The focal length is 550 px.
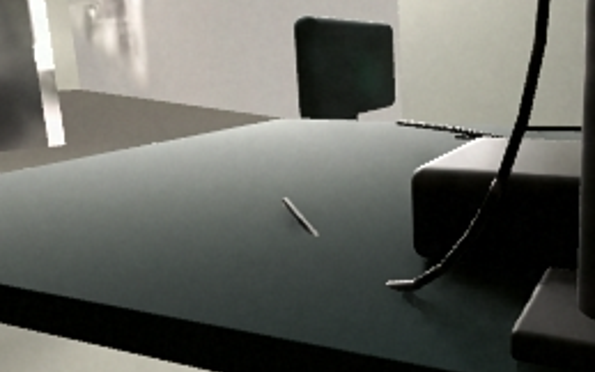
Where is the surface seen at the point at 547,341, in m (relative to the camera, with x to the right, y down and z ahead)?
(0.085, 0.054, 0.176)

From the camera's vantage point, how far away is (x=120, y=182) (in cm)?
54.3

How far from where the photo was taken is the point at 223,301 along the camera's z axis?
0.270m

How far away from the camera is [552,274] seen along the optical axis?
22.2cm

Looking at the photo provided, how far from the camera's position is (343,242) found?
0.329 meters

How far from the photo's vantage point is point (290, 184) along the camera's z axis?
0.482 meters

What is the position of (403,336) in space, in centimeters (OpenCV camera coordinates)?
(4.2, 5.9, 21.5)

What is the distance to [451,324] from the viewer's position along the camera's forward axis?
21.8 centimetres

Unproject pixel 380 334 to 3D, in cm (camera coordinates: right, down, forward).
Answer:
(3.4, 5.8, 22.0)

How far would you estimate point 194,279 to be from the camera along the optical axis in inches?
11.86

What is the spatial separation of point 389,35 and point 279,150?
849 millimetres

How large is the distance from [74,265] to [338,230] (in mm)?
139

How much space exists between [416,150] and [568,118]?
1.370 m

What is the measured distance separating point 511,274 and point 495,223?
2.7cm

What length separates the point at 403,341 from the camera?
0.696 ft

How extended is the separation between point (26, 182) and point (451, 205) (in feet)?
1.412

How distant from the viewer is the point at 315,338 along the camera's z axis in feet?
0.736
